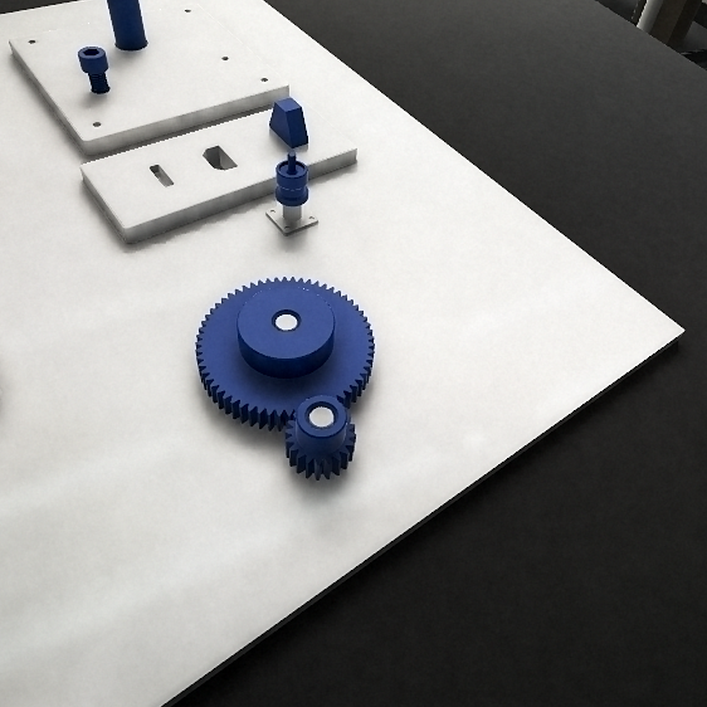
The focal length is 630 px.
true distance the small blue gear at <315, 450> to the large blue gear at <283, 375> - 3.1 cm
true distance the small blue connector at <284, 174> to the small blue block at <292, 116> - 4.7 cm
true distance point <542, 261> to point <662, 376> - 6.9 cm
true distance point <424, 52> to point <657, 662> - 35.7 cm
